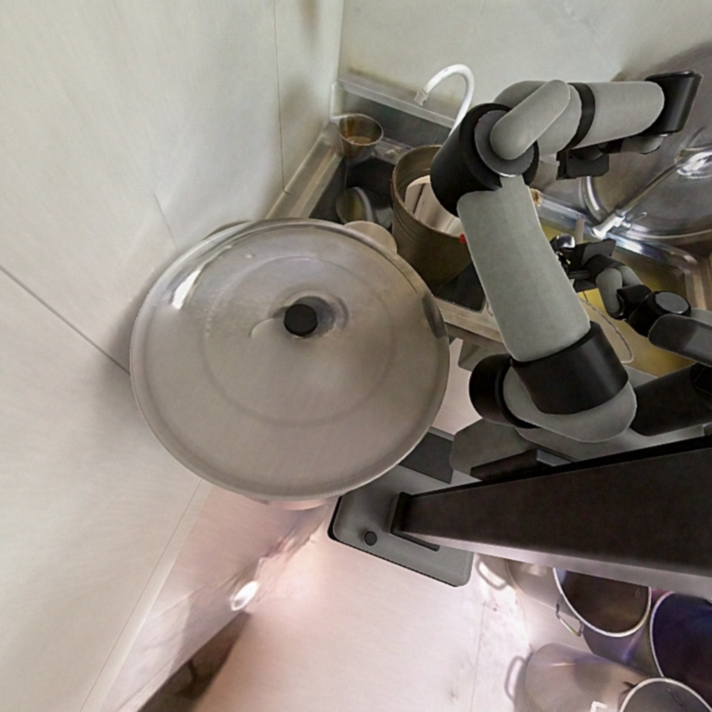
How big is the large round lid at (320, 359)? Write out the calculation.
True size ~ 45.3 cm
Endpoints: (129, 359), (449, 359)
Size in the image = 449 - 129 = 320 px
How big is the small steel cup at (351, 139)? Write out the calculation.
True size ~ 12.5 cm
Endpoints: (343, 153), (368, 116)
Size in the image = sqrt((368 - 343)**2 + (153 - 116)**2) = 45 px
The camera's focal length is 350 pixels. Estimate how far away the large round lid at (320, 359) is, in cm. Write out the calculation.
Distance = focal length * true size / size in the image = 350 * 45.3 / 320 = 49.5 cm
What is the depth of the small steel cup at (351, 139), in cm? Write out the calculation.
Distance = focal length * true size / size in the image = 350 * 12.5 / 45 = 97.2 cm
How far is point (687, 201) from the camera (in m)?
0.91
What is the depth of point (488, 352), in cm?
98.7
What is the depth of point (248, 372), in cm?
46.5
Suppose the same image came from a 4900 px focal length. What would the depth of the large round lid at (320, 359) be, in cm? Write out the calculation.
Distance = focal length * true size / size in the image = 4900 * 45.3 / 320 = 693.7 cm
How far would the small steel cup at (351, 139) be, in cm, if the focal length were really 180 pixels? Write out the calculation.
Distance = focal length * true size / size in the image = 180 * 12.5 / 45 = 50.0 cm
